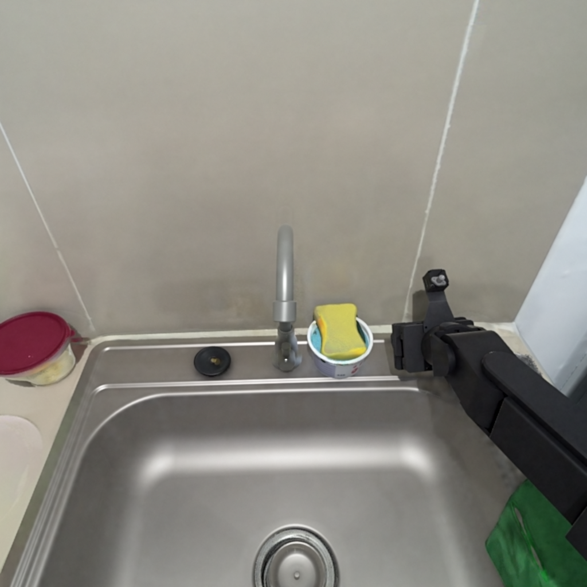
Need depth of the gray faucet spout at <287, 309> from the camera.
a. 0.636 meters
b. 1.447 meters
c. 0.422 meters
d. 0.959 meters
c
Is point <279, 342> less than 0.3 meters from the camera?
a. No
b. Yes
a
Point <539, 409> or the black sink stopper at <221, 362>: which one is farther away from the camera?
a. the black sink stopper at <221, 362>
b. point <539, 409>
a
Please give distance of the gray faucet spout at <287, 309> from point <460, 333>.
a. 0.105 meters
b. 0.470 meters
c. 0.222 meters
c
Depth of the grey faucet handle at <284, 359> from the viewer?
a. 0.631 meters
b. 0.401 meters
a
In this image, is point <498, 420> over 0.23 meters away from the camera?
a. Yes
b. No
a
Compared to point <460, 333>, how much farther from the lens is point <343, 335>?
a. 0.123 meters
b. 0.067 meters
a
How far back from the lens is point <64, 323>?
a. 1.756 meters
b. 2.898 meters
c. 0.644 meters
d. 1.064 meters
c
